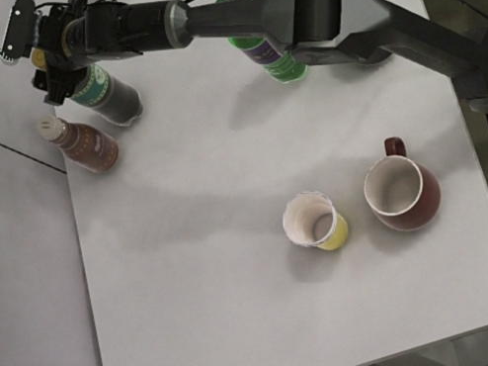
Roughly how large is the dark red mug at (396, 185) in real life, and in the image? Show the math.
Physical size ≈ 10.6 cm
Edges: (375, 163), (429, 221)
Apparent size = √((429 - 375)² + (221 - 163)²) = 79 px
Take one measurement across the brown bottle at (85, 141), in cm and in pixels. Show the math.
Physical size ≈ 5.7 cm
Edges: (75, 163), (93, 127)
Apparent size = √((93 - 75)² + (163 - 127)²) = 40 px
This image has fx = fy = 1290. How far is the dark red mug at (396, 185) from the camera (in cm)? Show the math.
Distance = focal length × physical size / apparent size = 1290 × 10.6 / 79 = 173.1 cm
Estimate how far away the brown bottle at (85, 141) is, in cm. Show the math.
Distance = focal length × physical size / apparent size = 1290 × 5.7 / 40 = 183.8 cm
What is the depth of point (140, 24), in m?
1.47
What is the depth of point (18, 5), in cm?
156.9
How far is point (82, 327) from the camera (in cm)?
185.0
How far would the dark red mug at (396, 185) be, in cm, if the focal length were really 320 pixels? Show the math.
Distance = focal length × physical size / apparent size = 320 × 10.6 / 79 = 42.9 cm
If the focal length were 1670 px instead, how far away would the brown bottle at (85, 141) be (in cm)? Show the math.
Distance = focal length × physical size / apparent size = 1670 × 5.7 / 40 = 238.0 cm
